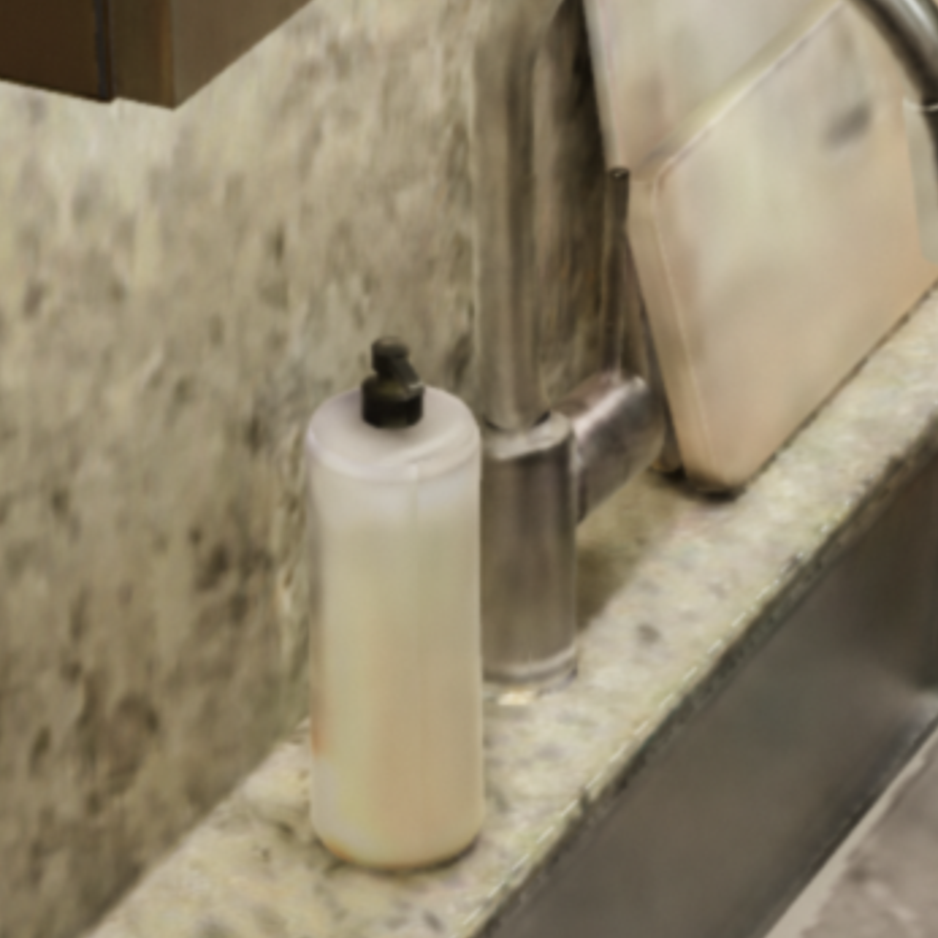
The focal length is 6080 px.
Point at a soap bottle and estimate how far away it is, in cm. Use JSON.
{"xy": [402, 722], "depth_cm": 224.9}
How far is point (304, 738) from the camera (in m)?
2.365
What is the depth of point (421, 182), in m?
2.379
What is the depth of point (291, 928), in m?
2.250
